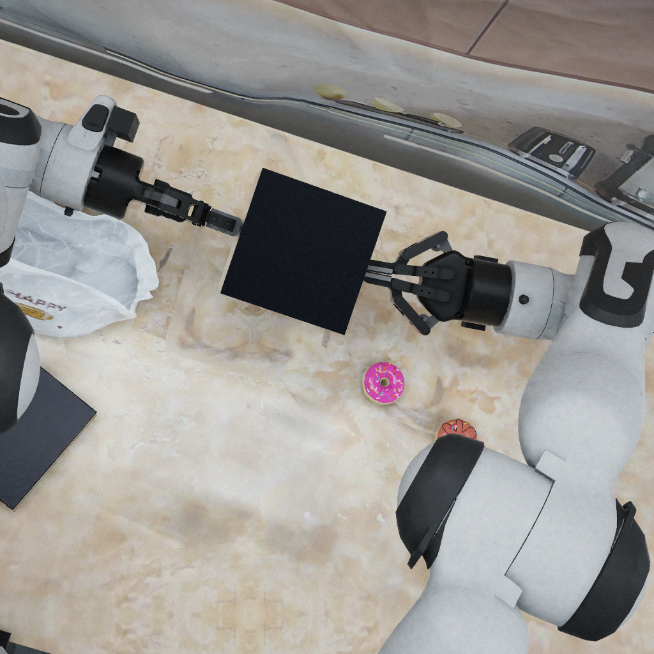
farther target (the black box at x=306, y=259, the pink mini donut at x=388, y=395) = pink mini donut
front-most of the spot at x=496, y=453, the spot at x=347, y=411 = spot at x=496, y=453
the spot at x=110, y=416 depth (from camera) (m) = 1.45
camera depth of the spot at x=74, y=418 (m) = 1.42
the spot at x=590, y=264 z distance from camera (m) = 1.26
the spot at x=330, y=344 depth estimate (m) = 1.53
the spot at x=236, y=363 camera range (m) = 1.50
